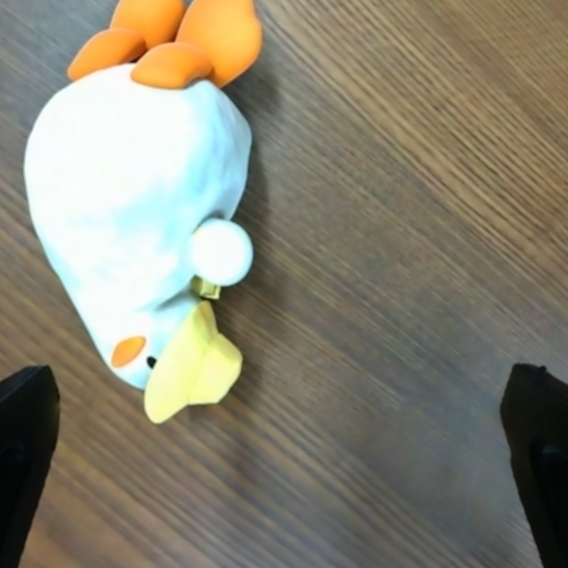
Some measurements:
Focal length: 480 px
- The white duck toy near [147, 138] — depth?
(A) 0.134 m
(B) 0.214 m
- A
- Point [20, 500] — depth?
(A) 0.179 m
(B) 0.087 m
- B
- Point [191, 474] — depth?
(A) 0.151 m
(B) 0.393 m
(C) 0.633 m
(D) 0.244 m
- D
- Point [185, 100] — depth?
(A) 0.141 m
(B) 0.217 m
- A
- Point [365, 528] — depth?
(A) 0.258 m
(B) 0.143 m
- A
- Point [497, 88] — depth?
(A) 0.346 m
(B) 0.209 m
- B
